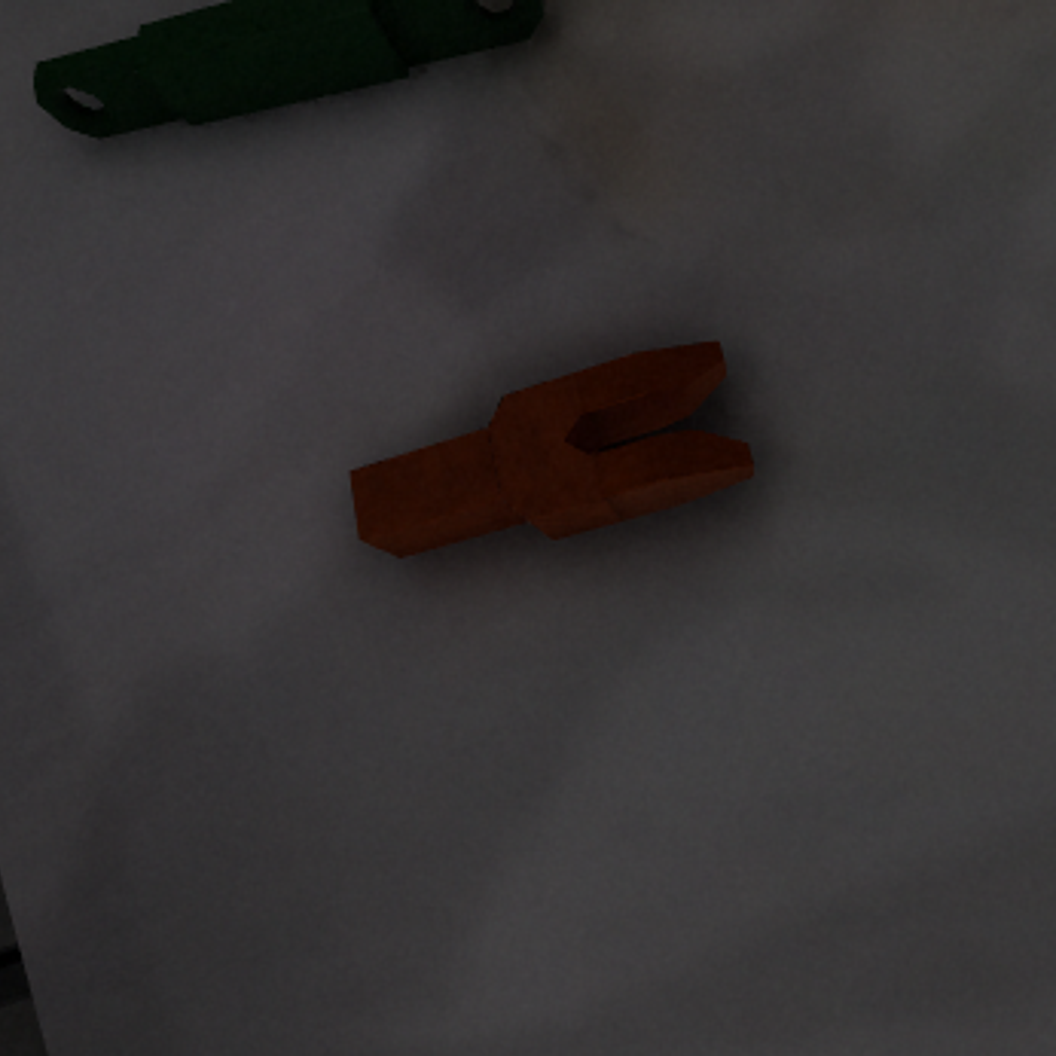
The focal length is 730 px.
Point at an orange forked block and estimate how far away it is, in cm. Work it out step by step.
Position in the image: (465, 477)
Edge pixels: (524, 387), (567, 536)
Span in pixels = √((567 - 524)² + (536 - 387)²) = 155 px
Actual span ≈ 2.8 cm
Depth = focal length × actual span / span in pixels = 730 × 2.8 / 155 = 13.2 cm
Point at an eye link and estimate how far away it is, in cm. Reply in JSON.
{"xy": [248, 77], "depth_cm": 16.9}
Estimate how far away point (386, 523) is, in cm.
13.2
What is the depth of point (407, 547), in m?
0.14
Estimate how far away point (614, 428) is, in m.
0.14
